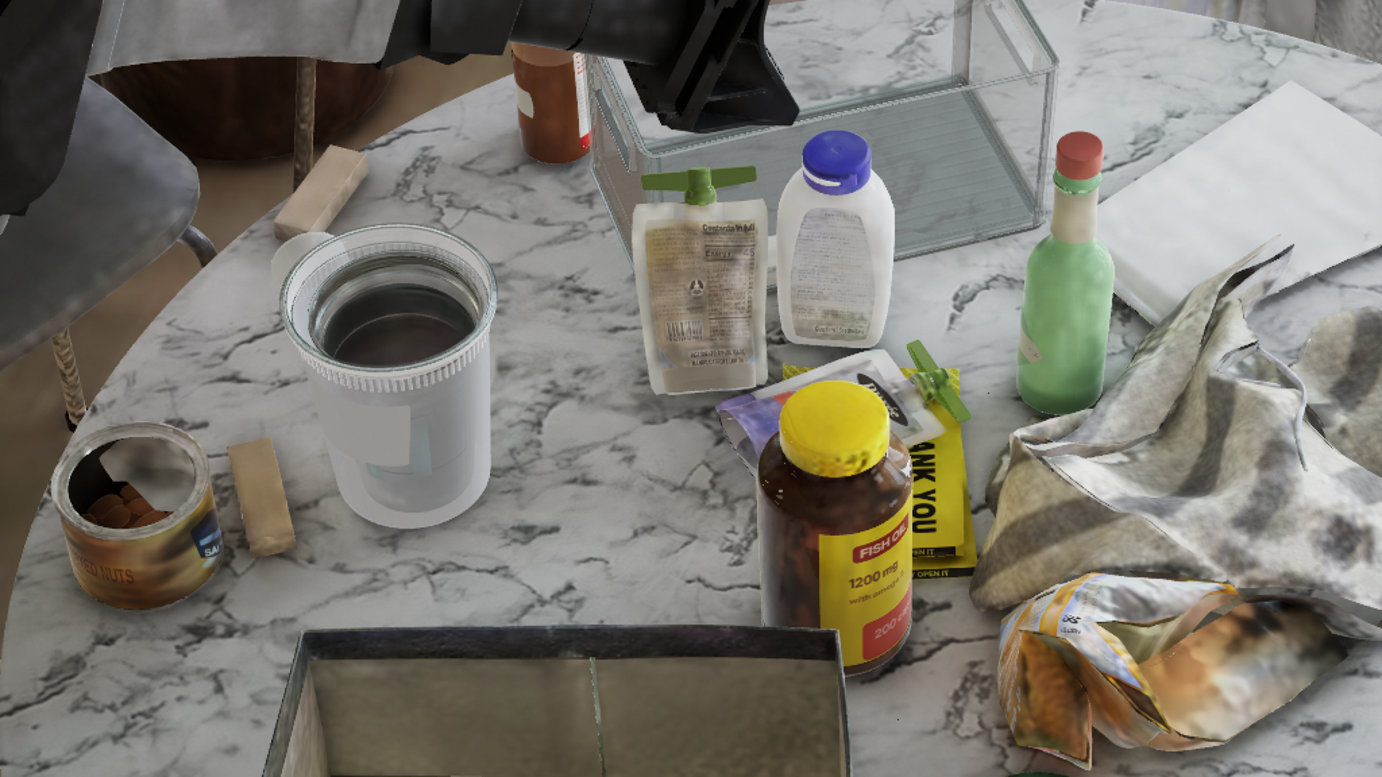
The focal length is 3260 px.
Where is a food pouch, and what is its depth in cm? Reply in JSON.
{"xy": [703, 278], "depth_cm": 184.8}
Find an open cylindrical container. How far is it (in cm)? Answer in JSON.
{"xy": [154, 514], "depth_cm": 180.3}
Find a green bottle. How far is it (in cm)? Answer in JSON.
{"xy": [1074, 263], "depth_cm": 179.5}
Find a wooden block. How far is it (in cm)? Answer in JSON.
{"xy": [308, 205], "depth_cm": 199.2}
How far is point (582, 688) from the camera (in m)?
1.640
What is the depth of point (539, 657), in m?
1.626
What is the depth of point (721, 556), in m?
1.798
